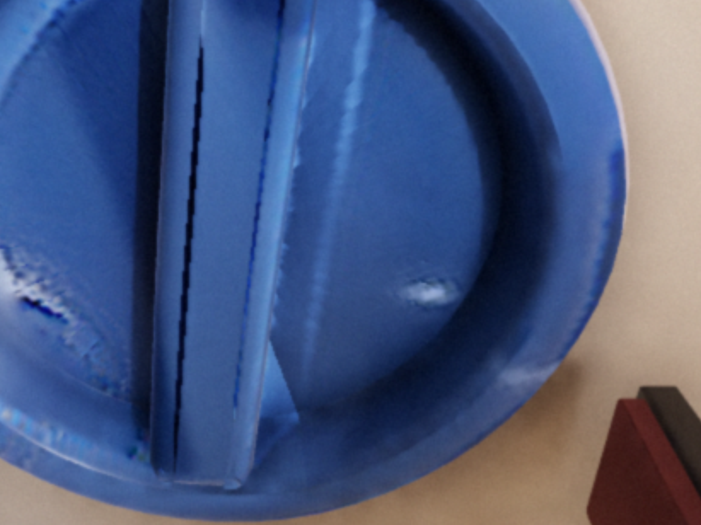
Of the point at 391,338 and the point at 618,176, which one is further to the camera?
the point at 391,338

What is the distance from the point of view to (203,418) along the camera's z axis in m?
0.101

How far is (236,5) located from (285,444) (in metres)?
0.061

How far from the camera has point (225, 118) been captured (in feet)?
0.262

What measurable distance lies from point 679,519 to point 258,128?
60mm

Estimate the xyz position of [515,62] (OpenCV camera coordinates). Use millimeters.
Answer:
(15, -19, 80)

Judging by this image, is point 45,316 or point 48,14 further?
point 45,316

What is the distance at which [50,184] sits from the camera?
9.2 cm

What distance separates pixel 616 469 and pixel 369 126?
2.12 inches

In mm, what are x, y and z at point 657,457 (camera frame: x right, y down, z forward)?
(35, 22, 99)

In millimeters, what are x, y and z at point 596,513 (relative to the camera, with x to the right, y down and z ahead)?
(32, 33, 115)

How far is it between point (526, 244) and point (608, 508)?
0.039 metres

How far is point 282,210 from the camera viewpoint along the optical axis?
0.286ft

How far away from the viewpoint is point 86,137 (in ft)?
0.293

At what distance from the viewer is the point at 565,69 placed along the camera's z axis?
8.0 centimetres

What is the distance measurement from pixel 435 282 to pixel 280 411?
0.029 metres

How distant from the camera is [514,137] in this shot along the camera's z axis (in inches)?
3.62

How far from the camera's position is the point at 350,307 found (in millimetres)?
105

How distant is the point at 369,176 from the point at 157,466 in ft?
0.151

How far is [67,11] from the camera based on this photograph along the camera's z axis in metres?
0.082
